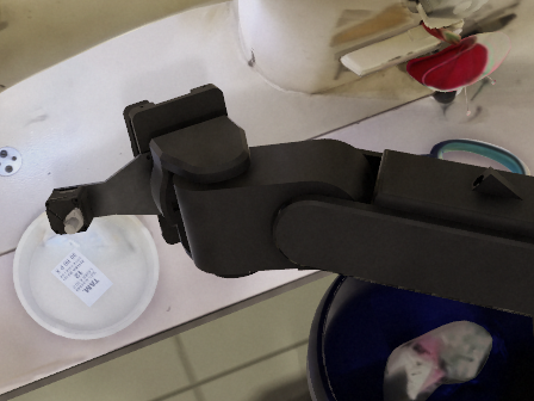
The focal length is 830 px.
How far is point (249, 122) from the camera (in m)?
0.677
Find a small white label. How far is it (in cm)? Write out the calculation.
Pixel: (79, 270)
Opposite edges: (63, 260), (101, 294)
Apparent size = √((101 - 63)² + (294 - 260)²) = 51 px
True size ≈ 4.0 cm
Depth = focal length · true size / apparent size = 830 · 4.0 / 51 = 65.1 cm
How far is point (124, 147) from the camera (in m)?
0.671
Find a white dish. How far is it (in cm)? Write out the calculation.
Pixel: (111, 251)
Opposite edges: (13, 273), (158, 279)
Apparent size = √((158 - 13)² + (279 - 273)²) = 145 px
True size ≈ 10.9 cm
Depth = focal length · true size / apparent size = 830 · 10.9 / 145 = 62.4 cm
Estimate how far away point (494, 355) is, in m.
1.287
